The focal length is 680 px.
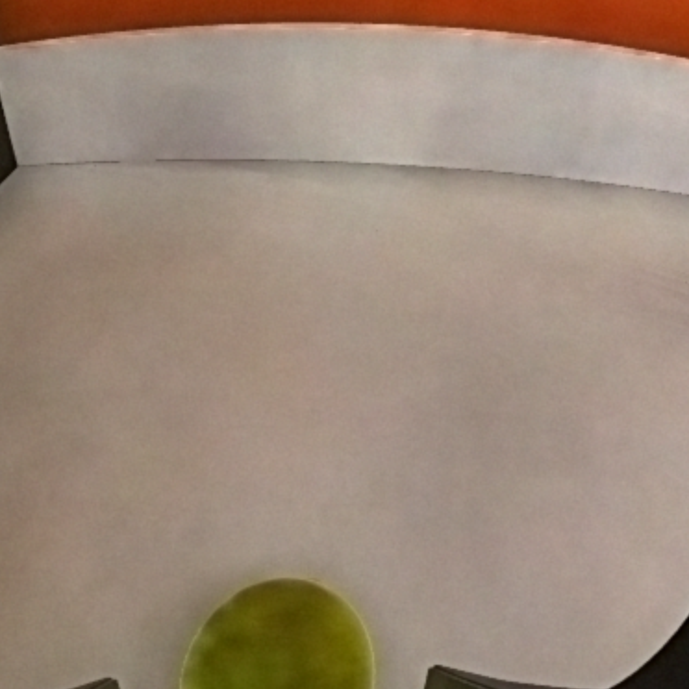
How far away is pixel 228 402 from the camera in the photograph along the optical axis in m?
0.297

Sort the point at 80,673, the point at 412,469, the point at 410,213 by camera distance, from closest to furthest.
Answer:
the point at 80,673, the point at 412,469, the point at 410,213

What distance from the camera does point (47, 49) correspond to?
0.437 metres

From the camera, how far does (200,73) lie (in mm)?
451

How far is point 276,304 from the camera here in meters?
0.354

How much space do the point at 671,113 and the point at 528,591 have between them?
14.75 inches

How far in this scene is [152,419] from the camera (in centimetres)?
28.8

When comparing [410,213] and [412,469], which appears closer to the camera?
[412,469]

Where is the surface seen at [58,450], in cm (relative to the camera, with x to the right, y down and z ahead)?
(-12.3, 4.6, 27.1)

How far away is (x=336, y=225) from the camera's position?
1.376 feet

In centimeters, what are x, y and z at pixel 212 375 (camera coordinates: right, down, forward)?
(-6.2, 1.4, 31.1)

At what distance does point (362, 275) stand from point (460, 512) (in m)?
0.163

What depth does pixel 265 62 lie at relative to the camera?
1.456 ft

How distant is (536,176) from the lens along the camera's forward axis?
485 mm

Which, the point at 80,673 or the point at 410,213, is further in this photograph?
the point at 410,213

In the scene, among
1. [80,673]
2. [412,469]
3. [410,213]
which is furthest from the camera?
[410,213]

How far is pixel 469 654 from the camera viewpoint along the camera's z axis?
0.209 m

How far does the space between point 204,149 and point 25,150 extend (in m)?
0.153

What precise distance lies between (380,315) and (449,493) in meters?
0.116

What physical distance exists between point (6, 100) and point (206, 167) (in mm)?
174

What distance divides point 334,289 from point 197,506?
154mm

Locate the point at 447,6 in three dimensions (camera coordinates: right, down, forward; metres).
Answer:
(0.078, -0.231, 0.426)
